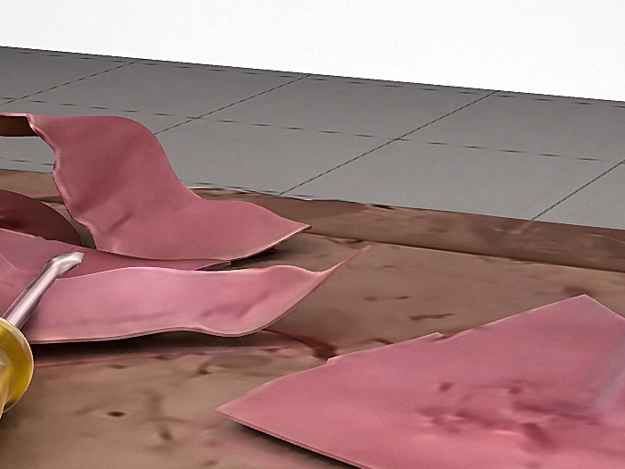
<question>For this photo, is the spot at pixel 90,277 or the spot at pixel 528,442 closer to the camera? Answer in JSON.</question>
<answer>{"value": "spot at pixel 528,442"}</answer>
<question>How far is the spot at pixel 54,239 from me, looking through this camera? Give it in millimeters. Answer in JSON.</question>
<answer>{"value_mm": 571}</answer>
<question>How far away from the viewer does the spot at pixel 623,340 sit? Give it in millimeters. Answer in JSON.</question>
<answer>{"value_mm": 477}</answer>
<question>What's nearer the camera in this picture, the spot at pixel 97,218 or the spot at pixel 407,433? Answer in JSON.</question>
<answer>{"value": "spot at pixel 407,433"}</answer>
<question>Tell me how far into the scene the pink scrap located at 141,184 sits, measured from the camera. Give it in millimeters. Answer in JSON.</question>
<answer>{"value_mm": 573}</answer>
<question>Find the depth of the spot at pixel 111,155. Give it in millimeters. Answer in JSON.</question>
<answer>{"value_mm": 577}</answer>
